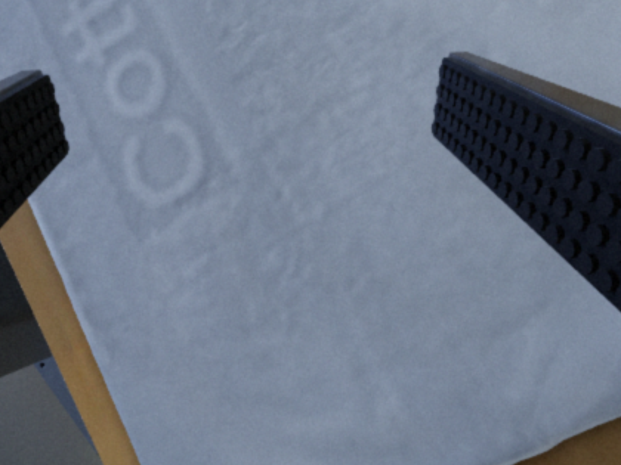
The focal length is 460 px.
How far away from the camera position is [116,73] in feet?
0.93

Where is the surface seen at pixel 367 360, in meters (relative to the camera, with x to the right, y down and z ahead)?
(0.030, 0.070, 0.264)

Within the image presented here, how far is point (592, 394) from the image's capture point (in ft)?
0.81

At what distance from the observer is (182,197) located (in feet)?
0.91

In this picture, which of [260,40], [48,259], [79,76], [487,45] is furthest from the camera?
[48,259]

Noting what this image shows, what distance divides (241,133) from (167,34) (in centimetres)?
8.2

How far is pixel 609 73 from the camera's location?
0.780 ft

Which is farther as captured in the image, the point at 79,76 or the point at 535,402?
the point at 79,76

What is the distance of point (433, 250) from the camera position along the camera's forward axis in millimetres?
255

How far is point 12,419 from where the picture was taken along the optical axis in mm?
1208

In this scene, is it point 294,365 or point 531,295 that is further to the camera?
point 294,365

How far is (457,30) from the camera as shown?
0.816ft

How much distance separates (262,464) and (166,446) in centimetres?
6.1

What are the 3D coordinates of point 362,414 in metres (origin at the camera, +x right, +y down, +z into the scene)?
(0.028, 0.099, 0.265)

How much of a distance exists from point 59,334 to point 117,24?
0.21 meters

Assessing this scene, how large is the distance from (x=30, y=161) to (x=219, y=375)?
0.700 ft

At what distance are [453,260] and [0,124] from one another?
0.728 feet

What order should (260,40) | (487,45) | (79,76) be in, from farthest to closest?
(79,76), (260,40), (487,45)

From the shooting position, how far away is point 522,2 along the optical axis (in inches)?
9.54

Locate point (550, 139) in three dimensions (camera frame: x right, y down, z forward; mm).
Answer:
(37, -15, 74)

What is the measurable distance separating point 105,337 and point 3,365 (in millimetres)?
274

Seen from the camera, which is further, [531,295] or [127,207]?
[127,207]

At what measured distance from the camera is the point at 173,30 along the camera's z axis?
0.905 ft
